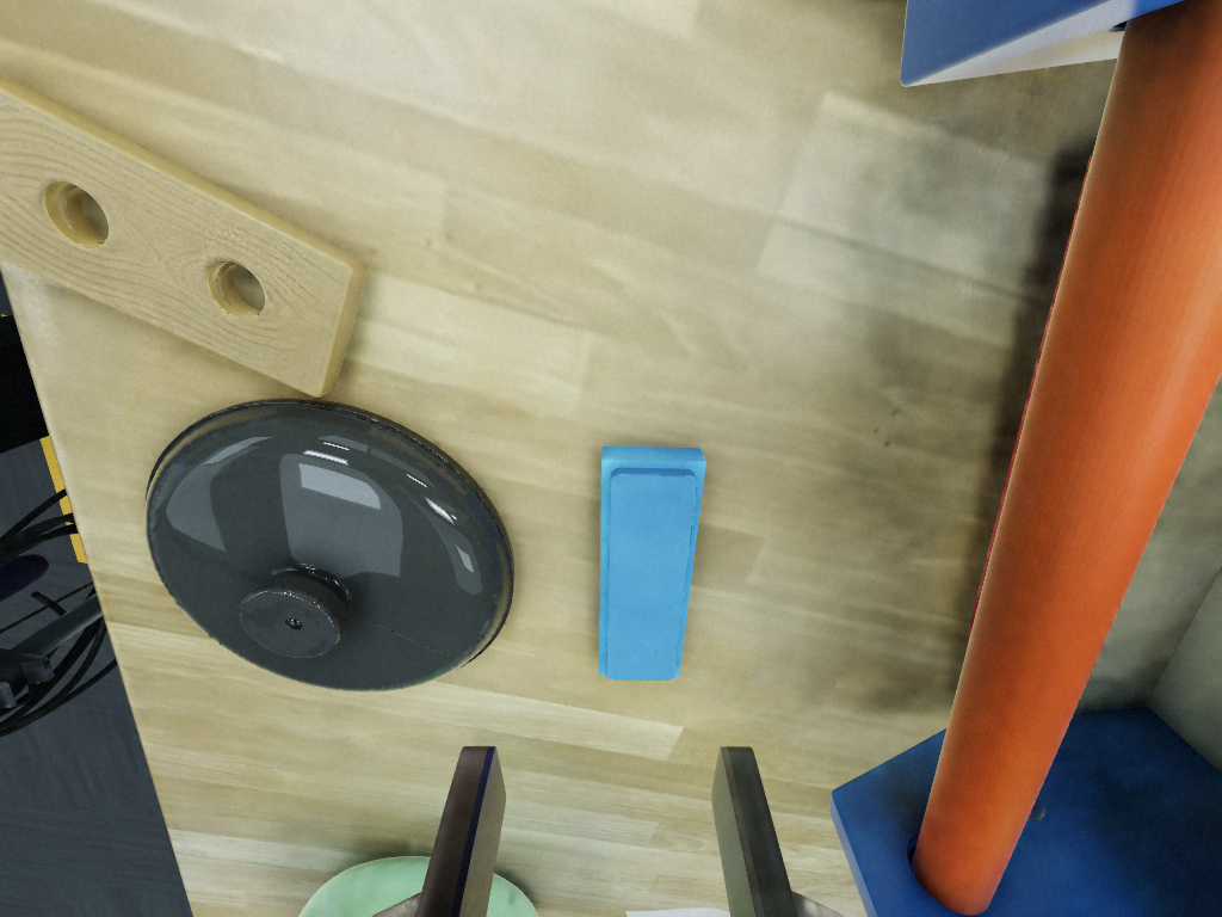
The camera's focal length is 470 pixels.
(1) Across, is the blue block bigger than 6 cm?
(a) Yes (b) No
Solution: b
